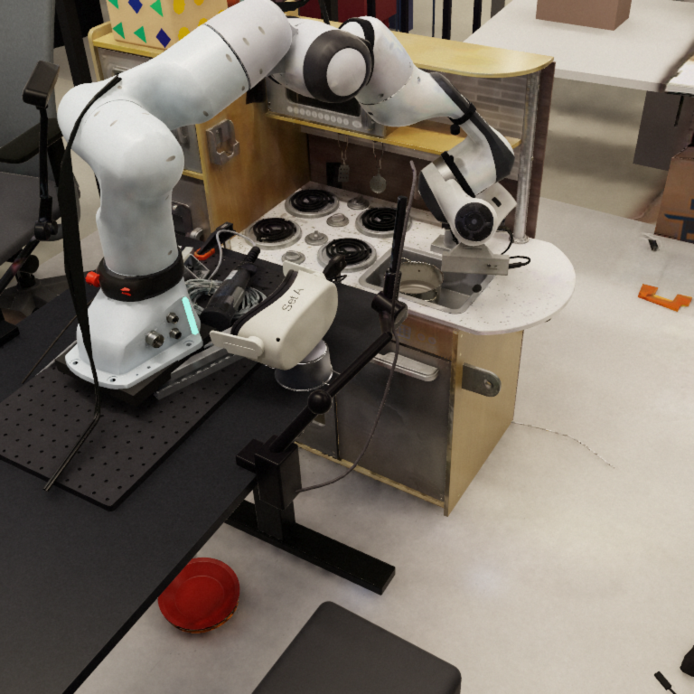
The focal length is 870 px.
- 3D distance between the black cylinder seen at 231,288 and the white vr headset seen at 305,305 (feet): 0.8
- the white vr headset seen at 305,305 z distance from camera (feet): 4.3
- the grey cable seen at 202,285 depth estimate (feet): 5.2
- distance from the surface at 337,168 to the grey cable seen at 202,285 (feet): 2.4
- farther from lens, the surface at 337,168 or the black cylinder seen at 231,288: surface at 337,168
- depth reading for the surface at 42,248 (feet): 10.3
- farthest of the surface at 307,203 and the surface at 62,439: surface at 307,203
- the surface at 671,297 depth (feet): 9.1
